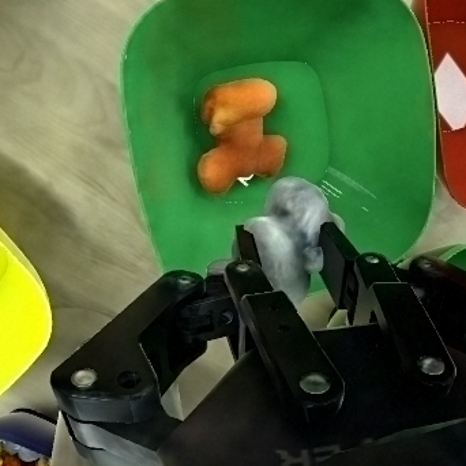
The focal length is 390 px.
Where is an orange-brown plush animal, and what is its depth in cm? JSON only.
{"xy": [244, 154], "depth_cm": 26.2}
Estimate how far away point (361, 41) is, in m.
0.245
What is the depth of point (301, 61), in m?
0.278
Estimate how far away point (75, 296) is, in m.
0.305
